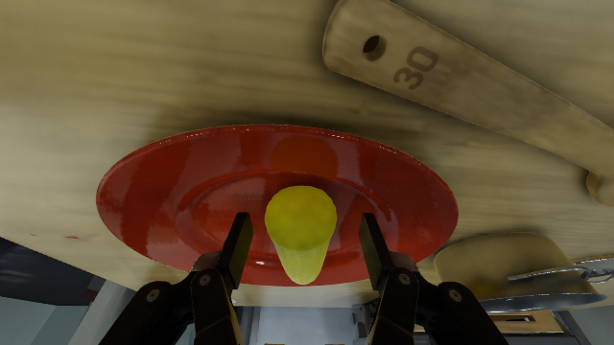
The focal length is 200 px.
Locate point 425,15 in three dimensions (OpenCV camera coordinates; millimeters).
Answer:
(41, -54, 68)

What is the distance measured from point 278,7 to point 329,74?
0.029m

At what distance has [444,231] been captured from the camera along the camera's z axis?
0.142 metres

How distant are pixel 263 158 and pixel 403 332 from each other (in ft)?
0.278

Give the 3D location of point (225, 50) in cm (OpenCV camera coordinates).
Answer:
(-3.1, -4.7, 7.6)

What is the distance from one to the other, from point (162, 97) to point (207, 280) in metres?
0.084

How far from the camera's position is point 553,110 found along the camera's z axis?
84 millimetres

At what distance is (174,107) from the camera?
0.308ft

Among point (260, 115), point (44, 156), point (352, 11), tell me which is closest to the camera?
point (352, 11)

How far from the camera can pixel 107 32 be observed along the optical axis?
0.071m

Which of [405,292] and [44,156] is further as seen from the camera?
[44,156]

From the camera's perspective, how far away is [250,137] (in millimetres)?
78

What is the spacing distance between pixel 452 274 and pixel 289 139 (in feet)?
0.792

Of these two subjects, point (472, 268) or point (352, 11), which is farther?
point (472, 268)

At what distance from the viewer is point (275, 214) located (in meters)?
0.114

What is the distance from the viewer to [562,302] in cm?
20.6

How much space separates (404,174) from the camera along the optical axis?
0.097 m

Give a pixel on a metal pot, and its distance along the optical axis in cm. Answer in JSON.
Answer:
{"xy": [540, 268], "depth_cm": 16.9}

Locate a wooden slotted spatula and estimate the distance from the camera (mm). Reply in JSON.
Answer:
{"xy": [488, 86], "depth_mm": 77}
